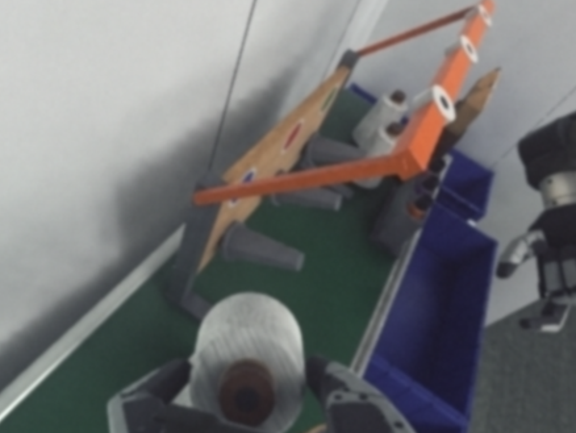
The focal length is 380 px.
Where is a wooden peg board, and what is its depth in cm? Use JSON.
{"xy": [229, 194], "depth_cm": 29.8}
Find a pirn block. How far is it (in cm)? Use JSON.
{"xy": [392, 228], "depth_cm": 64.2}
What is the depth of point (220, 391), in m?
0.162
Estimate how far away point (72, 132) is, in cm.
33.9
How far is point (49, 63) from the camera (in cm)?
27.8
